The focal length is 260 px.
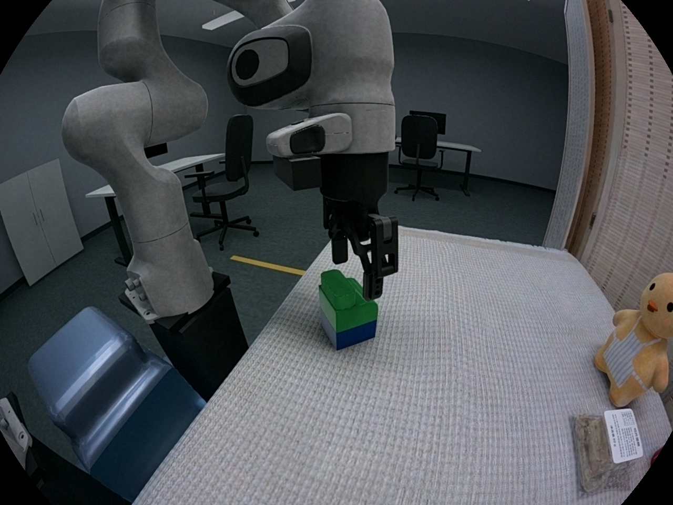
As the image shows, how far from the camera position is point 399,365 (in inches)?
12.79

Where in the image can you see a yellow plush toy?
(609, 358)

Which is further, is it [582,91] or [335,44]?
[582,91]

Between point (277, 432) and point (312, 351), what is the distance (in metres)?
0.129

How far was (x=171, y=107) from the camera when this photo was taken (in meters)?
0.288

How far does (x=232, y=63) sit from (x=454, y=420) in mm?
460

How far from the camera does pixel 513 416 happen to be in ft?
0.748

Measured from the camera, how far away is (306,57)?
0.188m

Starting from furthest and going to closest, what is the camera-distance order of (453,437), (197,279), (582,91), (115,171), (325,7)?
(582,91)
(197,279)
(115,171)
(453,437)
(325,7)

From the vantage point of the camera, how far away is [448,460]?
19.9 centimetres

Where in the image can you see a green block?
(345, 316)

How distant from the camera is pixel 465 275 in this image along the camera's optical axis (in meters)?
0.509

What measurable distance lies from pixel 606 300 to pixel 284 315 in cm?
72.0

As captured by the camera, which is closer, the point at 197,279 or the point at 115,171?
the point at 115,171

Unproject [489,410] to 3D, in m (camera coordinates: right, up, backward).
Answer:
(0.189, -0.195, -0.244)

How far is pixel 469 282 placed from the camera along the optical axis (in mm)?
486

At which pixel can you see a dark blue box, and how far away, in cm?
(352, 338), 35.2 cm

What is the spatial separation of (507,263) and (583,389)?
0.366 metres

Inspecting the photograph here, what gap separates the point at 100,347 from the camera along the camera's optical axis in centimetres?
27.6

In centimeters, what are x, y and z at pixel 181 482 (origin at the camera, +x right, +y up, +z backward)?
(-16.2, -24.0, -16.3)

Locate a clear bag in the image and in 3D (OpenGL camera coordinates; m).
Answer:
[578, 424], at (0.304, -0.216, -0.176)
